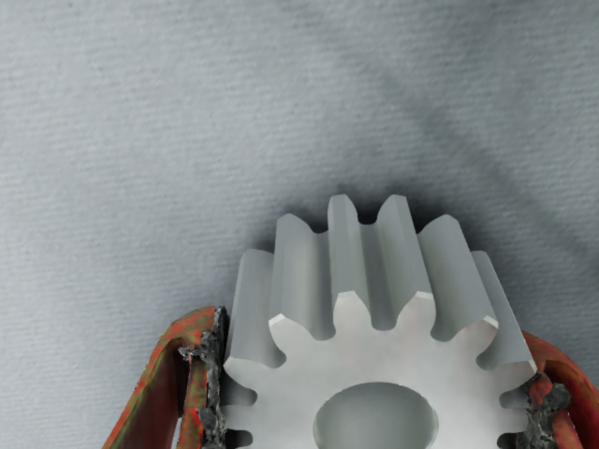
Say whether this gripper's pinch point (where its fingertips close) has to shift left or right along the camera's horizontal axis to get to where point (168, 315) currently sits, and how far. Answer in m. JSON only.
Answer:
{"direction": "left", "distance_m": 0.031}

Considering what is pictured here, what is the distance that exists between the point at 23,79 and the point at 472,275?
0.066 meters

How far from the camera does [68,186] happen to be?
4.05 inches

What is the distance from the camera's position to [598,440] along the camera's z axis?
0.276 ft

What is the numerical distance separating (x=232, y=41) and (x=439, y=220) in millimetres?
39

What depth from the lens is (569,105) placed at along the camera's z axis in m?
0.097

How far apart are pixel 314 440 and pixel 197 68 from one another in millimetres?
52

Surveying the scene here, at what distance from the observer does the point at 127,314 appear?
0.115 meters

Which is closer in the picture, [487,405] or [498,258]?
[487,405]

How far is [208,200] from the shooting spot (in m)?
0.104

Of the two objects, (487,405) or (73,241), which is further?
(73,241)

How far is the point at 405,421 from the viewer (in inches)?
3.74

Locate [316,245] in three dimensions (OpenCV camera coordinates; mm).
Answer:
(2, 3, 98)

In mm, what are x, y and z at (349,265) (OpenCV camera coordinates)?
(6, 5, 81)

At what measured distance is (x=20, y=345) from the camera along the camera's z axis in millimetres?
118

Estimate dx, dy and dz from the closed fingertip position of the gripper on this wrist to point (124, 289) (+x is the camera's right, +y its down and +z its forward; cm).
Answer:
(-3.8, -0.9, 0.7)

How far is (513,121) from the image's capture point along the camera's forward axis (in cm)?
9.8

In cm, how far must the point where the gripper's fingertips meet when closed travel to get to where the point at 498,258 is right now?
2.7

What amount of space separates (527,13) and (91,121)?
0.203 ft

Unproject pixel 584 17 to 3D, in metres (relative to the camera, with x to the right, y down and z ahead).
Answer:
(0.038, -0.028, 0.091)

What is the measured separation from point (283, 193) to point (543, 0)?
0.146 feet

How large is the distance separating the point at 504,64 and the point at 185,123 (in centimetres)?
4.5

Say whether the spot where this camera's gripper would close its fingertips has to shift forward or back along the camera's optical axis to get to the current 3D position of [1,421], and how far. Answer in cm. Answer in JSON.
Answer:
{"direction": "forward", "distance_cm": 2.2}

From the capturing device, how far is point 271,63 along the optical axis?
0.307 feet
